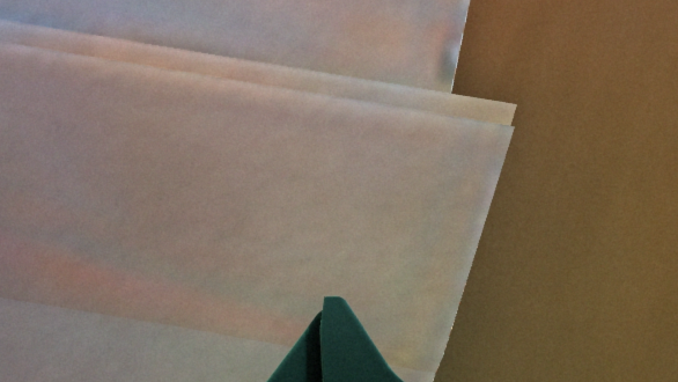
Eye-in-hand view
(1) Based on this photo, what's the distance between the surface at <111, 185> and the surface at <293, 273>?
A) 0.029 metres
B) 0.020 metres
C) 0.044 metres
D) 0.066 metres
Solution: C)
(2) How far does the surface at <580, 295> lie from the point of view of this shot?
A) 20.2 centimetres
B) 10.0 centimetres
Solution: A)
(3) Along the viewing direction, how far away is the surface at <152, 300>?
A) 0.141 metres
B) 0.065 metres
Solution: A)
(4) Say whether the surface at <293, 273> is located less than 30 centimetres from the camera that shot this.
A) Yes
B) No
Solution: A)
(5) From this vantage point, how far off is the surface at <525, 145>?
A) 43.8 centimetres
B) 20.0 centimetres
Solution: B)
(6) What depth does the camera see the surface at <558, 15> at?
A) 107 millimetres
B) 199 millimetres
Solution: B)
